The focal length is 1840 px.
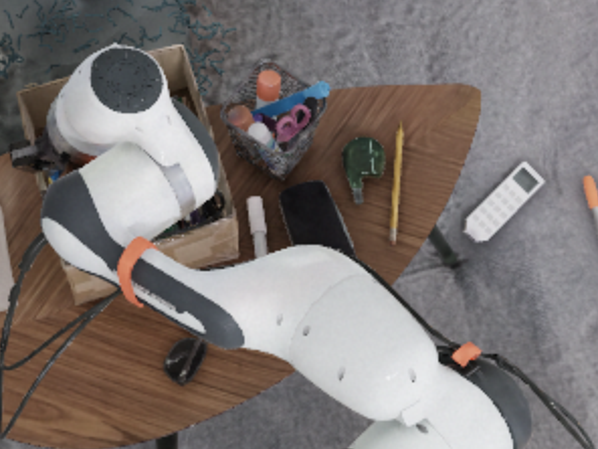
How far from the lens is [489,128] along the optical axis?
2.71 metres

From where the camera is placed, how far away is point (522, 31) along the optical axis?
108.58 inches

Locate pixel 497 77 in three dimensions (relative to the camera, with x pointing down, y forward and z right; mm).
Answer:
(-218, 2730, 297)

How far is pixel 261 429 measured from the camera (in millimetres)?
2529

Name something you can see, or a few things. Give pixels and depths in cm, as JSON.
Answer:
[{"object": "green correction tape dispenser", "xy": [356, 152], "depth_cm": 217.8}, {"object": "pen holder", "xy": [293, 152], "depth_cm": 211.0}]

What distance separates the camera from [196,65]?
8.923 feet

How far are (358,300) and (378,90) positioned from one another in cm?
62.8

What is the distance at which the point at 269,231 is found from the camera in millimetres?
2156

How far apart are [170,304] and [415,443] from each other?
0.27m

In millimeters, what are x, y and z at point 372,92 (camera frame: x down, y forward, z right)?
(-160, 2225, 89)

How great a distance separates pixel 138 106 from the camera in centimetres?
175.3

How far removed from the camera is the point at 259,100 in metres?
2.13

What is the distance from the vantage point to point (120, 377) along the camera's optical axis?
2.09 metres
